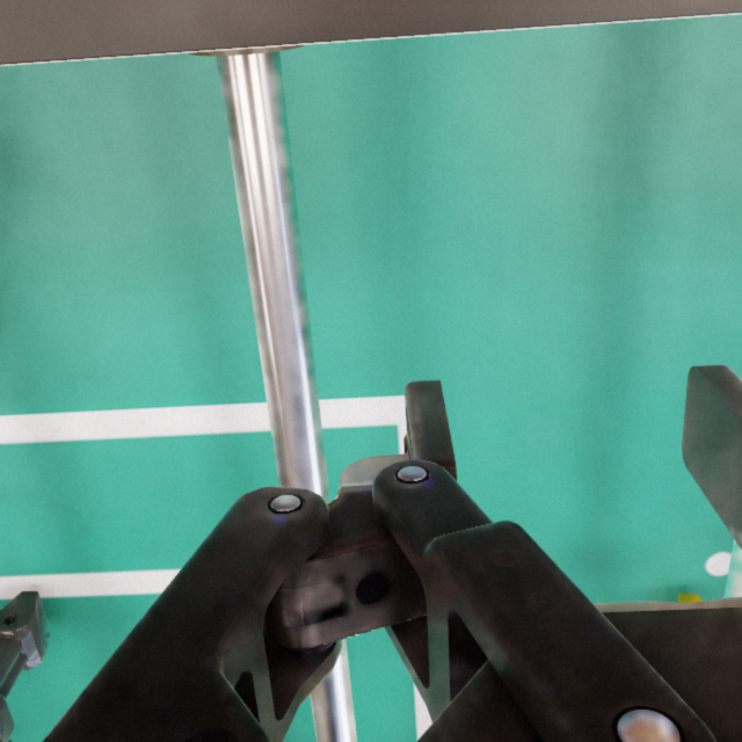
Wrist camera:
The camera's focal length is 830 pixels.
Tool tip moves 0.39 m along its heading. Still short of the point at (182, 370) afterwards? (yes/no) No
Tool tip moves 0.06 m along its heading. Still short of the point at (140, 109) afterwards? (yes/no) Yes
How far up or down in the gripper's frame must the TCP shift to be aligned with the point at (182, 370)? Down by 0.055 m
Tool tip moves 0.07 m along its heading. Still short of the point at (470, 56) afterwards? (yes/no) Yes
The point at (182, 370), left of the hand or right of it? Left
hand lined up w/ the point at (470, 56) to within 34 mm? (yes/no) No
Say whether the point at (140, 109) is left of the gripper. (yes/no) Yes
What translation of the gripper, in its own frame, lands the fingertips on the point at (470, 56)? Left by 0.008 m / up by 0.064 m / forward by 0.143 m
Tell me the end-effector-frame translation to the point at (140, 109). Left by 0.121 m / up by 0.047 m / forward by 0.145 m
